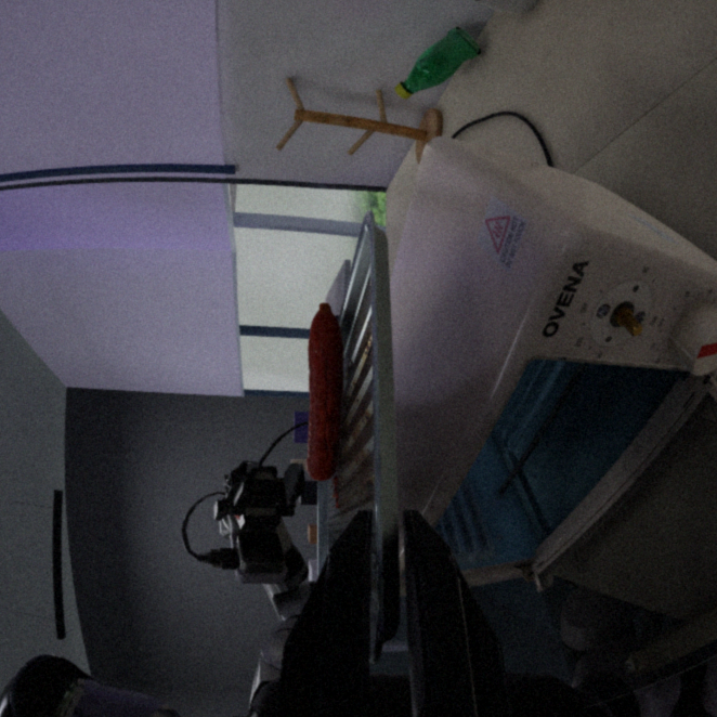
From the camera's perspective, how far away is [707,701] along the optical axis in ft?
0.658

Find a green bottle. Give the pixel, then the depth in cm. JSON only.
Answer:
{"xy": [442, 62], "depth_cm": 52.7}

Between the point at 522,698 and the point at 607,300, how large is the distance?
32.8 cm

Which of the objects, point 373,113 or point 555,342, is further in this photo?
point 373,113

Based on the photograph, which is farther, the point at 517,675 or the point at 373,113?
the point at 373,113

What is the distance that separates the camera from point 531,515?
365 mm

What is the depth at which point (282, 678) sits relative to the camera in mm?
61

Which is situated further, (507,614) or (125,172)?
(507,614)

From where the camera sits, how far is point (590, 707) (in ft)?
0.758

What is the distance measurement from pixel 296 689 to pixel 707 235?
0.324 metres

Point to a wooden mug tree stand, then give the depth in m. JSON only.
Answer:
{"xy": [429, 131], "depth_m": 0.715}

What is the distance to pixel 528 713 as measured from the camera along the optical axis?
22.8 cm

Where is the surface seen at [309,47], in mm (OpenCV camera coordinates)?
(-88, -529, 579)

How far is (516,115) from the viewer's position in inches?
17.21

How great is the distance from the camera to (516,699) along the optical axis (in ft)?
0.823

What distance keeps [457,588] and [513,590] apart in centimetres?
189.9

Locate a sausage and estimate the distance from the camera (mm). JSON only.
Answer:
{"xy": [321, 468], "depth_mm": 214}

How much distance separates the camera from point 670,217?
0.241m

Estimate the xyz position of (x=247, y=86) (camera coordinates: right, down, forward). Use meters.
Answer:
(-0.214, -0.517, 0.669)
